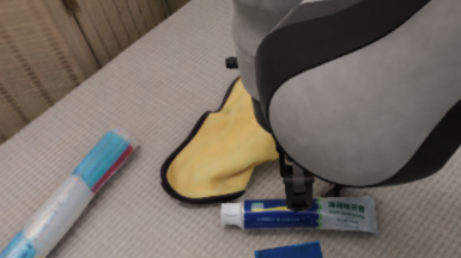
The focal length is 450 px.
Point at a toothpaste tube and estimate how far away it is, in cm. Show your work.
Position in the image: (258, 219)
Endpoints: (221, 209), (375, 215)
Size in pixels = sqrt((375 - 221)^2 + (215 - 209)^2) = 154 px
Actual size ≈ 19.5 cm
Distance = focal length * actual size / size in pixels = 450 * 19.5 / 154 = 57.0 cm
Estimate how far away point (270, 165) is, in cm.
63.6
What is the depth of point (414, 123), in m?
0.170
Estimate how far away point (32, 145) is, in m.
0.697
